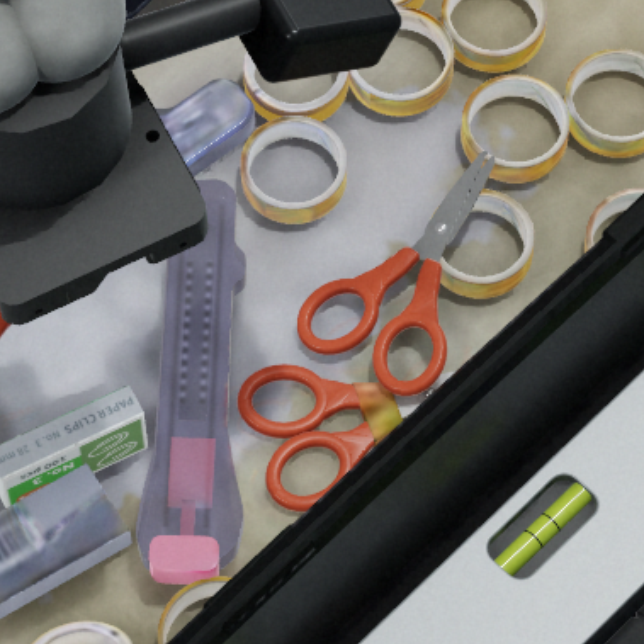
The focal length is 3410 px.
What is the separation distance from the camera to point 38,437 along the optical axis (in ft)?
3.576

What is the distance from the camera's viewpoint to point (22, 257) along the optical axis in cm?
95.5

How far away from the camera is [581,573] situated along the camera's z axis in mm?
1071

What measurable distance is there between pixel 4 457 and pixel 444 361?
0.148 metres

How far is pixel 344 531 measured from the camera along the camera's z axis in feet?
3.359

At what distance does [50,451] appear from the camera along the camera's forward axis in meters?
1.088

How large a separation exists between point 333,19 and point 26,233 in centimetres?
10.7

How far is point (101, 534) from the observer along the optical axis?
3.584 feet

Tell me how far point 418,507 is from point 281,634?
6.1 cm

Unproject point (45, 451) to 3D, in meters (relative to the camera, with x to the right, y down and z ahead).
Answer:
(-0.088, 0.041, 1.088)

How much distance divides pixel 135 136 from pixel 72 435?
15.1 cm

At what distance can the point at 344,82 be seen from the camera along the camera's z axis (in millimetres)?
1164

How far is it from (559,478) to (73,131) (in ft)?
0.775

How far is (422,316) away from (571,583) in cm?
10.9

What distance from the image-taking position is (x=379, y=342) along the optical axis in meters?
1.124

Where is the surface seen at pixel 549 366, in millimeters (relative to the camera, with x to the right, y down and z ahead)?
(71, 14, 1070)

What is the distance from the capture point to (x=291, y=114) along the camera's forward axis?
3.811ft

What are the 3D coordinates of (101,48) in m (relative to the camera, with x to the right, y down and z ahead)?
(-0.060, -0.074, 0.920)
